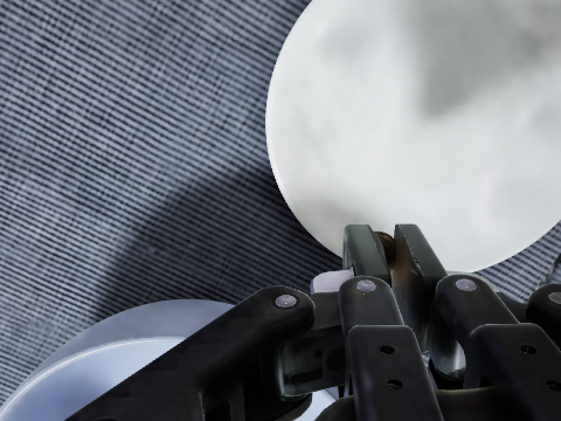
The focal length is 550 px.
how far away is the spot at pixel x=220, y=11 from the camera in this shot
Use a full sentence. -> The distance between the lens and the spot at pixel x=220, y=11 is 0.217 m.
how far away is the spot at pixel x=6, y=77 from the camera in this shot
Use a full sentence. -> The distance between the lens and the spot at pixel x=6, y=77 is 0.225 m.
how far away is the spot at pixel x=429, y=371 from the camera in this shot
Use a full sentence. -> The distance between the lens and the spot at pixel x=429, y=371 is 0.131 m.
how far away is the spot at pixel x=309, y=333 from the camera in this shot
Use a full sentence. -> The distance between the lens and the spot at pixel x=309, y=333 is 0.117 m.
